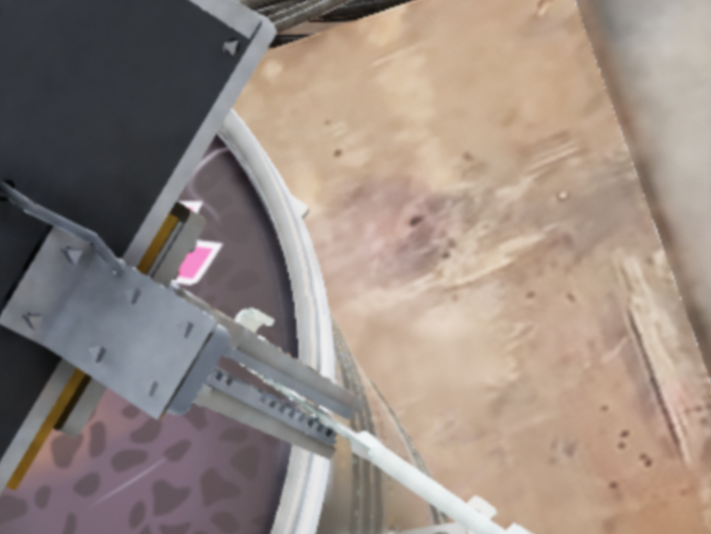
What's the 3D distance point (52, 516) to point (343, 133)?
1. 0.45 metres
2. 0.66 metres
2. 0.66 metres
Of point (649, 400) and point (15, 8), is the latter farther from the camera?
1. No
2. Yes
1. No
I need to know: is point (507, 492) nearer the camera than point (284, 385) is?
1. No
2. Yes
1. No
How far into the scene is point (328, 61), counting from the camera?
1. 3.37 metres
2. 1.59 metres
2. 1.59 metres
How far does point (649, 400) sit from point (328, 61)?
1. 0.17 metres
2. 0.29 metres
2. 0.29 metres
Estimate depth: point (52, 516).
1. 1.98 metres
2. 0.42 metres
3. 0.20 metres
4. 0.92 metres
4. 0.92 metres
